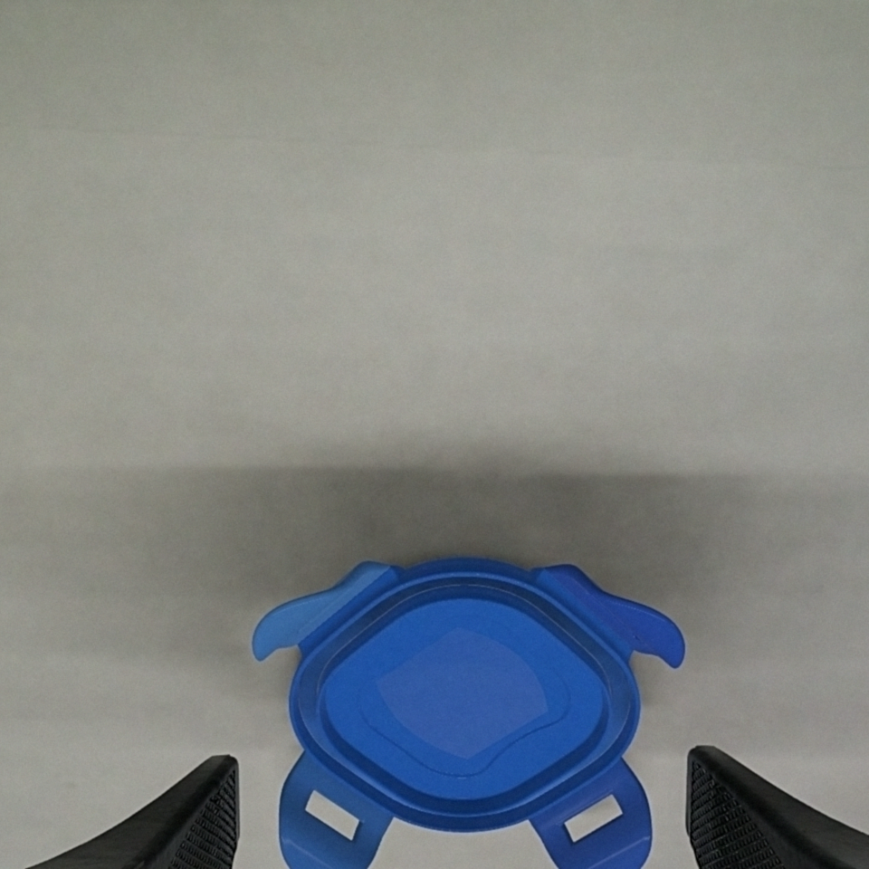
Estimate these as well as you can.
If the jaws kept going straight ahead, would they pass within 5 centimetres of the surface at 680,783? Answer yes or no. no
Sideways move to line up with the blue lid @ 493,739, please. right: 0.9 centimetres
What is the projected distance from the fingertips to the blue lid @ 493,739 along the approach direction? 3.1 centimetres
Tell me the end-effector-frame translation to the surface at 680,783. right: 6.2 centimetres, down: 2.0 centimetres, forward: 4.0 centimetres
